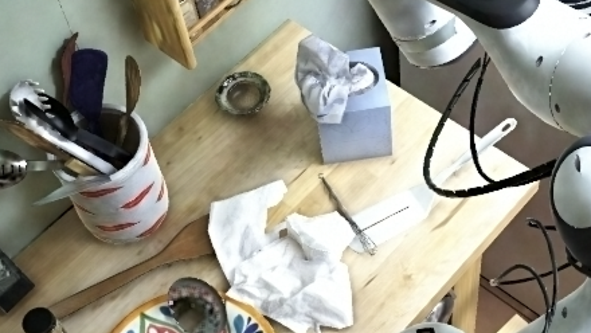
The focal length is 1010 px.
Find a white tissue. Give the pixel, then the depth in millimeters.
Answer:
(319,58), 1519 millimeters

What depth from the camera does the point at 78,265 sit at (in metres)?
1.541

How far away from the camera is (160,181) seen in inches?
60.00

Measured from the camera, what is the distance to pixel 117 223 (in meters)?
1.496

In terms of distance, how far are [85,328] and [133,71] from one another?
38.3 centimetres

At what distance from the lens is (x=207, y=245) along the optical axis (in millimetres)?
1526

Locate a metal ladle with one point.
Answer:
(208,321)

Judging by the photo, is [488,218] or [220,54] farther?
[220,54]

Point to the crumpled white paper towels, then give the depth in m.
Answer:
(285, 267), 1.485 m

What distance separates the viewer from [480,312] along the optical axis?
2430 mm

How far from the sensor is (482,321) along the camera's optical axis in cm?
241.5

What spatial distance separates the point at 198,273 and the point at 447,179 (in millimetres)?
411

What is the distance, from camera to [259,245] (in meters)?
1.512

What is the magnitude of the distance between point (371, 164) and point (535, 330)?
72.1 cm

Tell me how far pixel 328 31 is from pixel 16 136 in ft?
2.400

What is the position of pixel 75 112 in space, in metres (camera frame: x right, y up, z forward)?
(-0.318, 0.079, 1.479)

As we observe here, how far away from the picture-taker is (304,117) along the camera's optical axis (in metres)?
1.654

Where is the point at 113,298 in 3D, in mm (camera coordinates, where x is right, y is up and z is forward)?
(-269, -196, 1502)

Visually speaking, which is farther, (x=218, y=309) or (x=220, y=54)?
(x=220, y=54)

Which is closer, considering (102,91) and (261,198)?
(102,91)
